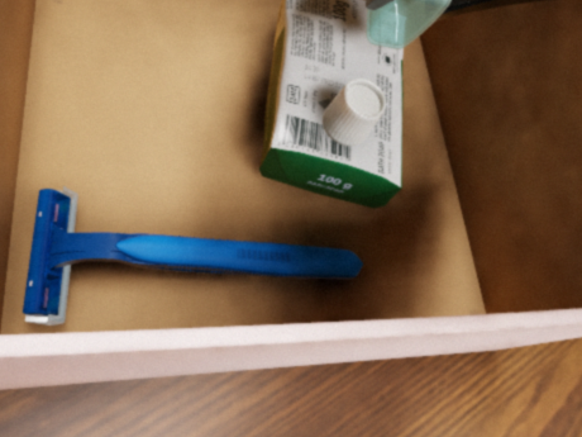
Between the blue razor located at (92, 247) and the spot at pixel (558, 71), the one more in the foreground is the blue razor located at (92, 247).
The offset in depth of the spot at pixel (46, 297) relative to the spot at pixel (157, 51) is -5.3 cm.
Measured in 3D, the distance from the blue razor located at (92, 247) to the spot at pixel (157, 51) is 9.4 cm.
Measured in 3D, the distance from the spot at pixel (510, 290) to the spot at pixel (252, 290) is 10.1 cm.
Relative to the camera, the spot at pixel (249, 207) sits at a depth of 18.2 cm.
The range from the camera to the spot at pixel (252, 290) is 17.0 cm.
